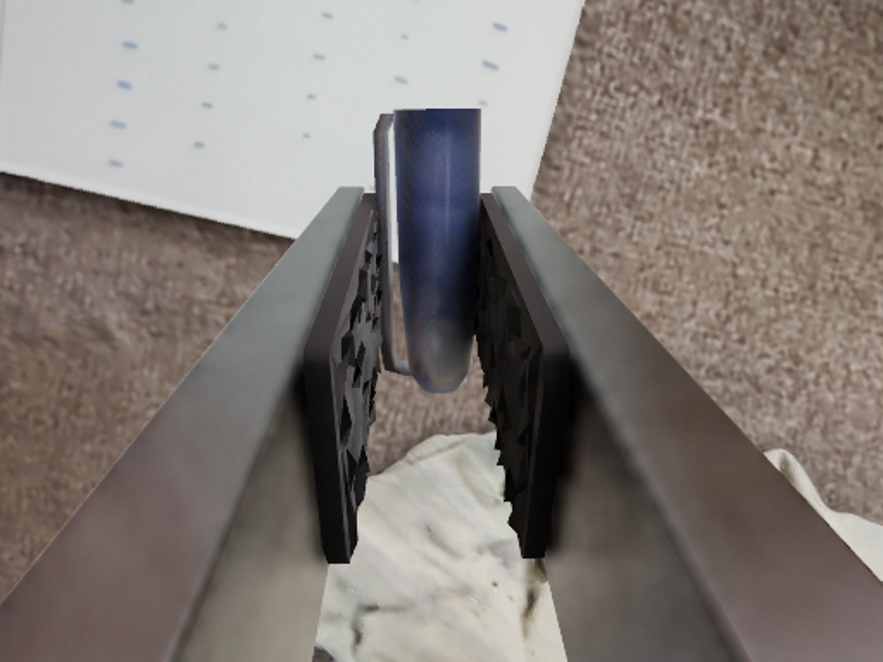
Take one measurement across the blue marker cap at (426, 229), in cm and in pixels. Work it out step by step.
True size ≈ 4.2 cm
Edges: (426, 109), (426, 391)
Size in the image = 391 - 109 = 282 px
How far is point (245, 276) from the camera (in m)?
0.165
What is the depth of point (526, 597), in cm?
18.5
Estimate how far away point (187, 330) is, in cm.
16.7
